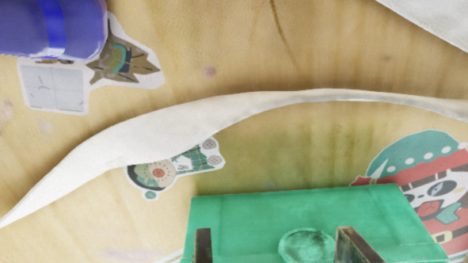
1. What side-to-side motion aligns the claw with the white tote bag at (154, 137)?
5.4 centimeters left
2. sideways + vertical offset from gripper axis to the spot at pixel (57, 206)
12.5 centimeters left, 1.4 centimeters down
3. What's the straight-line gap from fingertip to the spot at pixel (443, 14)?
11.6 centimeters
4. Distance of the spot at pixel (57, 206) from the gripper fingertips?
15.4 centimeters
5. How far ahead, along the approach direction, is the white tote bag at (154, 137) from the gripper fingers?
4.1 centimeters
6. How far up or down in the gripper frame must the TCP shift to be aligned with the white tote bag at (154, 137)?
3.9 centimeters up
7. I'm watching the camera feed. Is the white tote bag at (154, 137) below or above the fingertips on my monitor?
above
